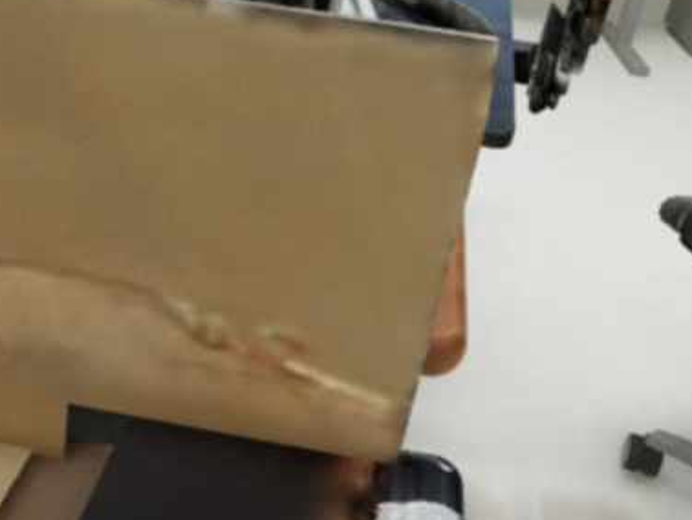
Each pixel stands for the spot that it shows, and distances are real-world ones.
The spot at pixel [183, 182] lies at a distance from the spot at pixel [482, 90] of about 11 cm.
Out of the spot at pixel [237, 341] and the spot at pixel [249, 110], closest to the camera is the spot at pixel [249, 110].
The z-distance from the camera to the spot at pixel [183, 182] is 28 cm.
